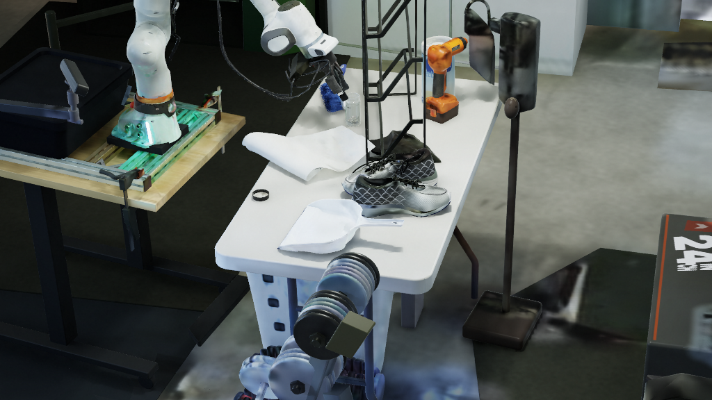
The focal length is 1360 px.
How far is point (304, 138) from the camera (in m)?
4.236
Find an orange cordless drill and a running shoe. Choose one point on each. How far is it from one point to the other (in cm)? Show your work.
Orange cordless drill: at (441, 55), depth ~ 420.9 cm
Running shoe: at (388, 202), depth ~ 383.7 cm
Difference in the image plane ~ 48.8 cm
Depth difference = 420.9 - 383.7 = 37.2 cm
Straight-line distance = sqrt(difference in the image plane**2 + depth difference**2) = sqrt(48.8**2 + 37.2**2) = 61.4 cm
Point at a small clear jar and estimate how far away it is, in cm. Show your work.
Location: (355, 120)
Edges: (353, 92), (353, 126)
Size in pixels = 126 - 92 = 34 px
Actual size ~ 10.7 cm
Depth = focal length * actual size / size in pixels = 1360 * 10.7 / 34 = 428.0 cm
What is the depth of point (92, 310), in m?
4.976
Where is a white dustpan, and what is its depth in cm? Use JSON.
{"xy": [329, 219], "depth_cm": 383.3}
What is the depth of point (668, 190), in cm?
559.6
